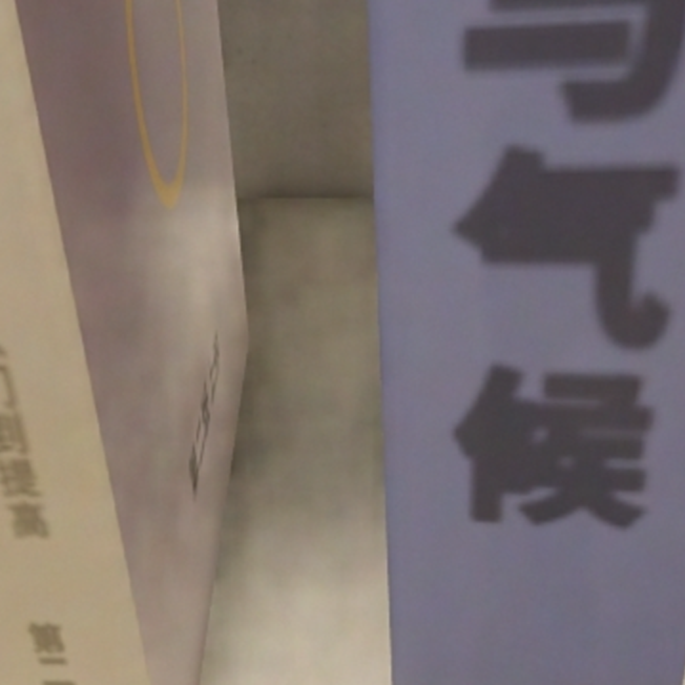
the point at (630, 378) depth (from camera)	10.8 centimetres.
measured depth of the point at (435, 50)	9.4 centimetres.
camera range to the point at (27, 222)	11.7 centimetres.
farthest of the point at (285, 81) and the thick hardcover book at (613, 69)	The point at (285, 81).
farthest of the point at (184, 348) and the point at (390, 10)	The point at (184, 348).
